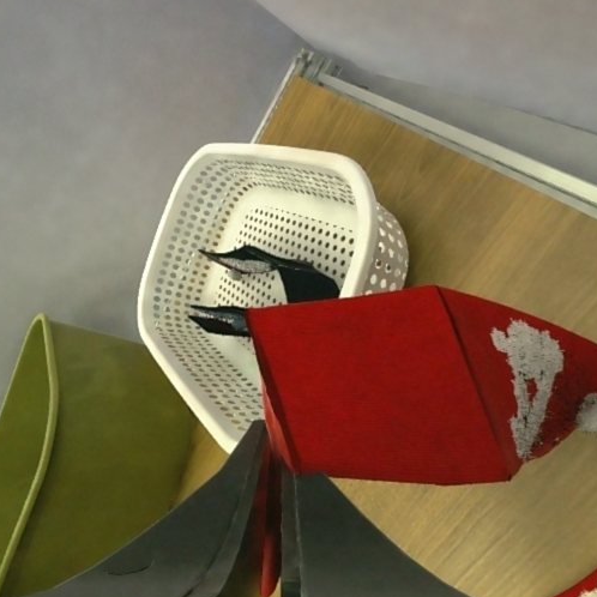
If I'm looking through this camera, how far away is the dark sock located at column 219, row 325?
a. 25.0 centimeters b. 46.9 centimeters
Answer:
b.
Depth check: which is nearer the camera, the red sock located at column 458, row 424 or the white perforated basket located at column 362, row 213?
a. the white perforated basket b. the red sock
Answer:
b.
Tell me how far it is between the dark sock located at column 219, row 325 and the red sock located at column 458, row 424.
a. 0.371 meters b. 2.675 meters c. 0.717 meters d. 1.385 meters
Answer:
a.
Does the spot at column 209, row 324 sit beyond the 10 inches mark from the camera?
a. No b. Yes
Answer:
b.
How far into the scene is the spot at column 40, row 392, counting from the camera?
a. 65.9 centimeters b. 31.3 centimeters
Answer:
a.
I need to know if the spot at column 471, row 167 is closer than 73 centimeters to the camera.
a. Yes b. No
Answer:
a.
